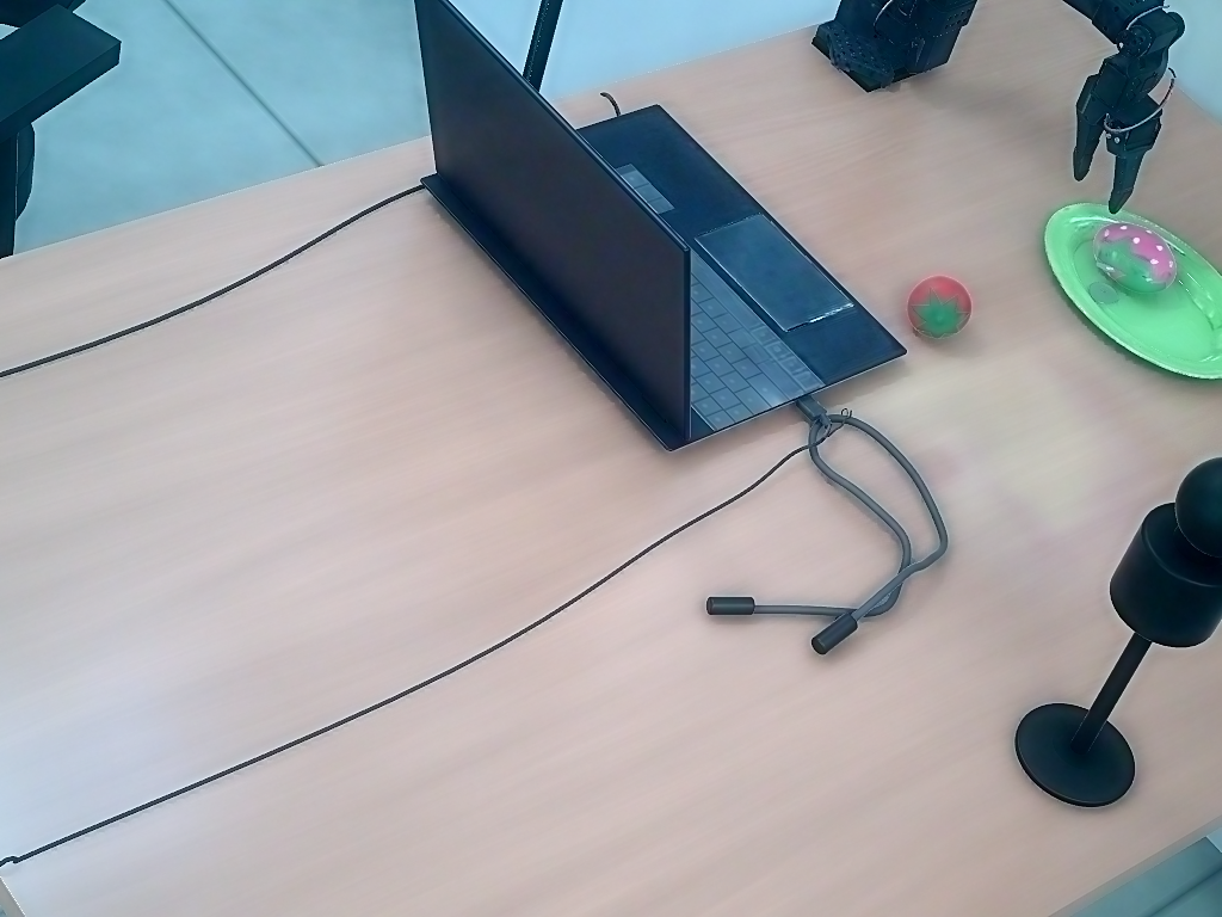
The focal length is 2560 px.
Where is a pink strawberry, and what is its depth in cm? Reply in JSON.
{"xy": [1152, 260], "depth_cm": 220.6}
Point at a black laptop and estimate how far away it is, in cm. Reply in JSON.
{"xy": [704, 265], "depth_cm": 210.3}
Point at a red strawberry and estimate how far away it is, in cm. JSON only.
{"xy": [944, 318], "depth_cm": 210.3}
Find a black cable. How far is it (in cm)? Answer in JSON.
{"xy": [820, 640], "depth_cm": 185.0}
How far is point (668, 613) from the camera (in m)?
1.86
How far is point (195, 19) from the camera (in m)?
3.39
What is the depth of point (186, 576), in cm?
177.8
